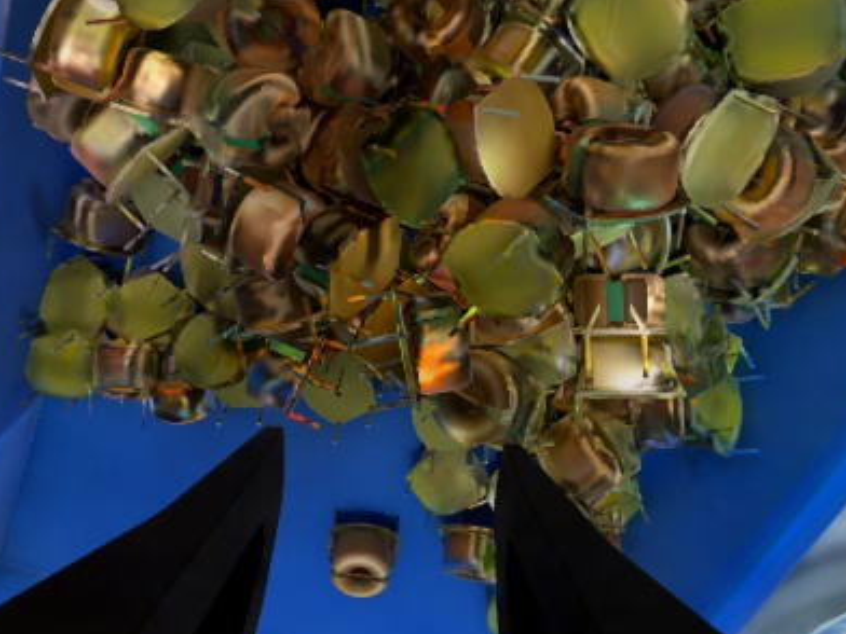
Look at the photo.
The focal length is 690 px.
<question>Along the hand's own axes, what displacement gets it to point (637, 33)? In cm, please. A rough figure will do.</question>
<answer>Move 6 cm to the right, 6 cm up and 10 cm forward.</answer>
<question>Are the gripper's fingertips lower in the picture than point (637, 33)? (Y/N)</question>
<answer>Y.</answer>
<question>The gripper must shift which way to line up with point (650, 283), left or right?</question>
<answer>From what I can see, right.</answer>
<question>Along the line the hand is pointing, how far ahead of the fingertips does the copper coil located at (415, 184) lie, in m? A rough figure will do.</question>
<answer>Roughly 0.08 m.</answer>
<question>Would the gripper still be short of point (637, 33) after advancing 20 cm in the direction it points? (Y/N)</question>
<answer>N</answer>
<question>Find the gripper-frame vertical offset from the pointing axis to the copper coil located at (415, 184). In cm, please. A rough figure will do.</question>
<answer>It's 2 cm up.</answer>
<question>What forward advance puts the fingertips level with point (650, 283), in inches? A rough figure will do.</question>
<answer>3 in.</answer>
